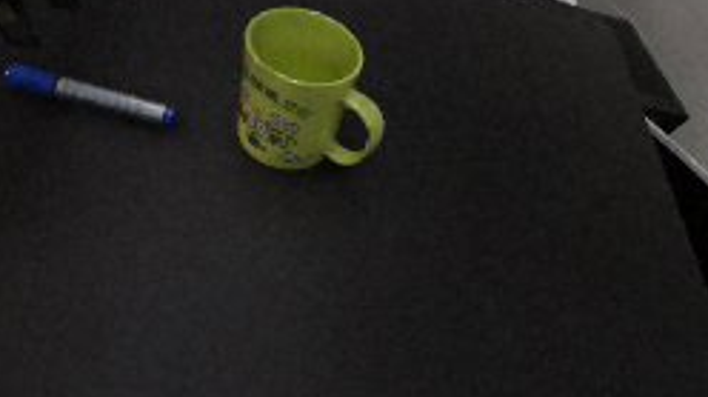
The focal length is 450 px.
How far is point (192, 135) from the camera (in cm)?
37.3
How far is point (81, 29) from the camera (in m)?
0.41
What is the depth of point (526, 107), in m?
0.51
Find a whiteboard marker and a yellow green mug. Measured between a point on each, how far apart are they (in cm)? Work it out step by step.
Whiteboard marker: pixel (61, 84), depth ≈ 34.8 cm
Yellow green mug: pixel (295, 115), depth ≈ 32.3 cm
Gap in the image plane ≈ 18.5 cm
Depth gap = 34.8 - 32.3 = 2.5 cm
Total distance = √(gap in the image plane² + depth gap²) = √(18.5² + 2.5²) = 18.7 cm
